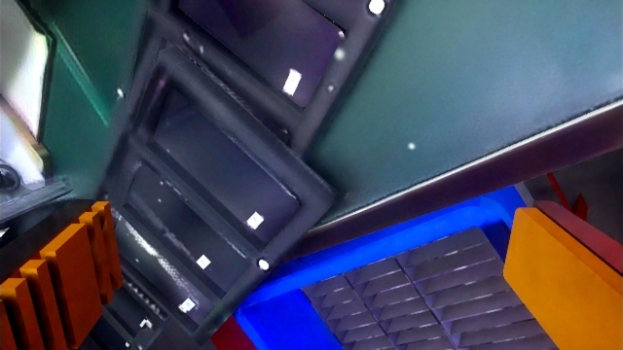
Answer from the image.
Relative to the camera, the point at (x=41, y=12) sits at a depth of 20.9 inches.
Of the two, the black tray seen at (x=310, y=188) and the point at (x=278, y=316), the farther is the point at (x=278, y=316).
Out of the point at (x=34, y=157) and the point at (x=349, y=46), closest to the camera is the point at (x=349, y=46).
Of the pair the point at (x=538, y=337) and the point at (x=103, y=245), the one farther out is the point at (x=538, y=337).
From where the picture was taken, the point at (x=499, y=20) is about 11.4 inches away.
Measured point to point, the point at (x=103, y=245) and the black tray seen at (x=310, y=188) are 11.5 inches apart.
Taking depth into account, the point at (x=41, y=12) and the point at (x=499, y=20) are 21.4 inches apart.
